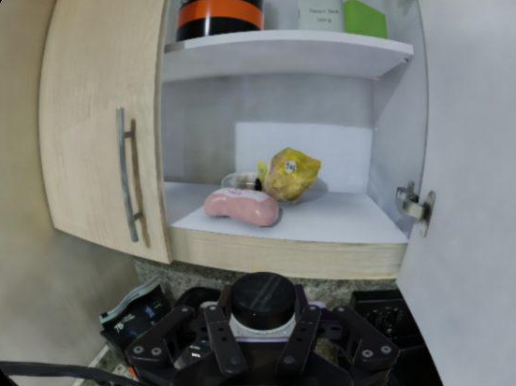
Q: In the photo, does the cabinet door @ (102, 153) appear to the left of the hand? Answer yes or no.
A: yes
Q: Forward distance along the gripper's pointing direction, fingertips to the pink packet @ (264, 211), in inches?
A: Approx. 6.3 in.
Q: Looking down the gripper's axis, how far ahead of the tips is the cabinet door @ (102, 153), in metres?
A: Roughly 0.136 m ahead of the tips.
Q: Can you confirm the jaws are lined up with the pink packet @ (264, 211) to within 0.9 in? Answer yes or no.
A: no
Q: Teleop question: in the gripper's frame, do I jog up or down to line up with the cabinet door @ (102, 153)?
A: It's up in the gripper's frame.
